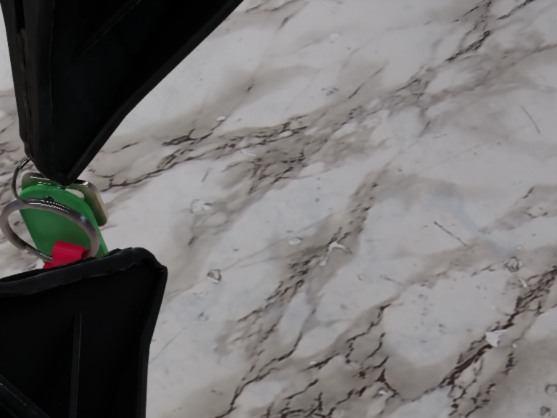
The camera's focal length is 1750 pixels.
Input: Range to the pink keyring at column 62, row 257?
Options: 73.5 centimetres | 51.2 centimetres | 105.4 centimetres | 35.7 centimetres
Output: 51.2 centimetres
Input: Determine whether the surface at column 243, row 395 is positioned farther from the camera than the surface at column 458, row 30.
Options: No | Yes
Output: No
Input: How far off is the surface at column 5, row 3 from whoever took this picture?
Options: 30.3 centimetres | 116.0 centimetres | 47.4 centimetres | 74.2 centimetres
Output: 47.4 centimetres
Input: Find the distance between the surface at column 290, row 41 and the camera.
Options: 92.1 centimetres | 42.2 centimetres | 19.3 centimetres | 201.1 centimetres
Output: 92.1 centimetres
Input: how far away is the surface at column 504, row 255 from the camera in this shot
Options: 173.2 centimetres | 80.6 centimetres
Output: 80.6 centimetres
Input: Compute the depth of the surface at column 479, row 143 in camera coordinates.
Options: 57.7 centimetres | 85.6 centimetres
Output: 85.6 centimetres
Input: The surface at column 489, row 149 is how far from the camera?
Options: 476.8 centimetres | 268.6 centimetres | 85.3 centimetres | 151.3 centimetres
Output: 85.3 centimetres
